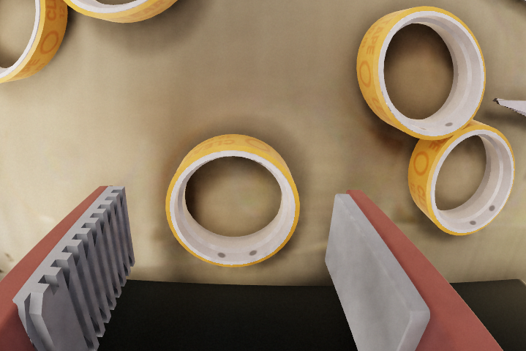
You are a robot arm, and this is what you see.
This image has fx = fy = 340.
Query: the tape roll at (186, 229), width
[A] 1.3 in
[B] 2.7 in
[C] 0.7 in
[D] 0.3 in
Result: [A] 1.3 in
